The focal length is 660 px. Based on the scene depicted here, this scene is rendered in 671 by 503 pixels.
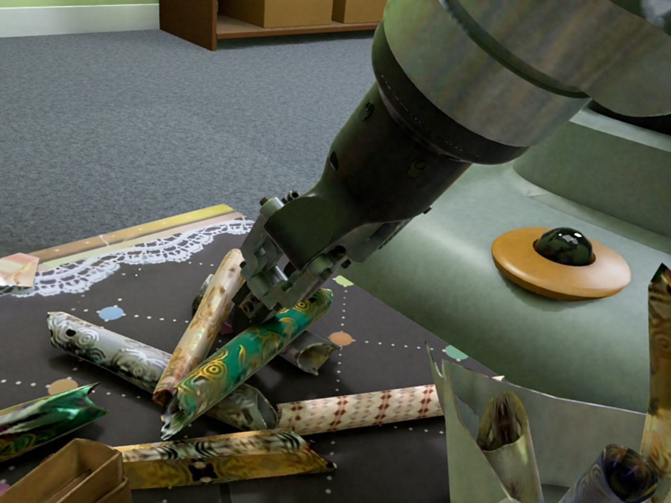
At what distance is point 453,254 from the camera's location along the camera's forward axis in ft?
1.626

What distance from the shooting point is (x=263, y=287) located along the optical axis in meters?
0.301

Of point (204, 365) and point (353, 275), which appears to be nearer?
point (204, 365)

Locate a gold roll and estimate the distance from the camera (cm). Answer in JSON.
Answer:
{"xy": [214, 463], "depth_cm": 28.7}

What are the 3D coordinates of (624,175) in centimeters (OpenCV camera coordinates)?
(22.1, -5.8, 51.3)

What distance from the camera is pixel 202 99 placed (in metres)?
1.634

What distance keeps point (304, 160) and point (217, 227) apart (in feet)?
2.786

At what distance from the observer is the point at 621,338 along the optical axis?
1.373 feet

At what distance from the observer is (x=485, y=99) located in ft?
0.661

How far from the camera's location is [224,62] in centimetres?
198.5

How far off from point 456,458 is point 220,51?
6.735ft

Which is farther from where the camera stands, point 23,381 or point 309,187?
point 309,187

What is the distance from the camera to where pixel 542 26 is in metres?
0.183

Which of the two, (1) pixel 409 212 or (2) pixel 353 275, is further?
(2) pixel 353 275

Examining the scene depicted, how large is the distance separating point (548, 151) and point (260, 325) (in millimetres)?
335

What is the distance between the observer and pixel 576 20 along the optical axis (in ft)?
0.590

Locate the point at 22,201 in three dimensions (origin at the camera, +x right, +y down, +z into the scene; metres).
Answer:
(-0.504, -0.080, 1.055)

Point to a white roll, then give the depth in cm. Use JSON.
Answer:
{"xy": [122, 353], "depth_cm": 33.3}

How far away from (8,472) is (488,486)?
0.670 ft

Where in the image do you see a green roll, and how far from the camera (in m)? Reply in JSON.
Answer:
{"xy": [73, 405], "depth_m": 0.292}
